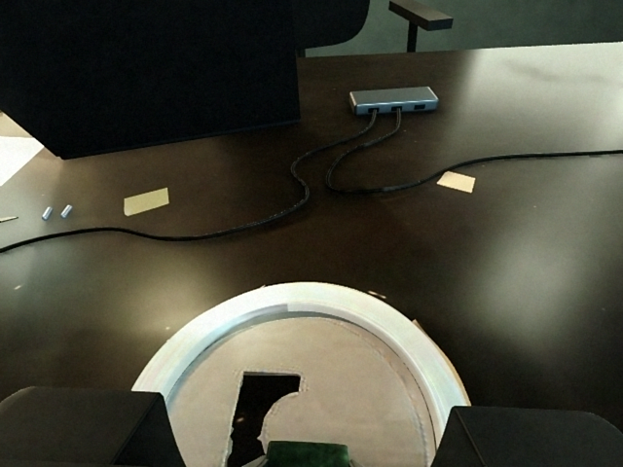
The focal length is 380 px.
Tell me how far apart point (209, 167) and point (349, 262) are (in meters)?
0.20

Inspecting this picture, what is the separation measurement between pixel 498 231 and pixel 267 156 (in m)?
0.25

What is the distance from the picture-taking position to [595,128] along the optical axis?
0.45m

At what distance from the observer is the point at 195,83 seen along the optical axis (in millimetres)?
381

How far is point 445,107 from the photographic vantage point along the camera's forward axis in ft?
1.66

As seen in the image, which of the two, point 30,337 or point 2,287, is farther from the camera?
point 2,287

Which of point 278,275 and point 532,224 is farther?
point 532,224

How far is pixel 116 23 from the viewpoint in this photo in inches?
12.02

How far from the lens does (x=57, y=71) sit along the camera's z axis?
1.085 ft

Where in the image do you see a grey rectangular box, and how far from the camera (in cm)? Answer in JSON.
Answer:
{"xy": [402, 95], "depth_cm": 49.6}

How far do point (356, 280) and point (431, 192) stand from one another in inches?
5.41

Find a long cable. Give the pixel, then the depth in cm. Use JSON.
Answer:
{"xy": [89, 230], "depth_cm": 33.9}

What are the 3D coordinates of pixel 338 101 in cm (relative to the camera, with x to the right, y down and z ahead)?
(3.7, -18.5, 53.1)

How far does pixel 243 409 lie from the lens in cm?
22.1

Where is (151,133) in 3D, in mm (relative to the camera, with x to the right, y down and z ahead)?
(-183, -114, 433)

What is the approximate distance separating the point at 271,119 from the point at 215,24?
144 mm

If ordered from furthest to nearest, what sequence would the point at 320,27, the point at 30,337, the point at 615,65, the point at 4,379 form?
the point at 320,27 > the point at 615,65 > the point at 30,337 > the point at 4,379

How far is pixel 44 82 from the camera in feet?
1.11

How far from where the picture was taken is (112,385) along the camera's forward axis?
23.4 centimetres
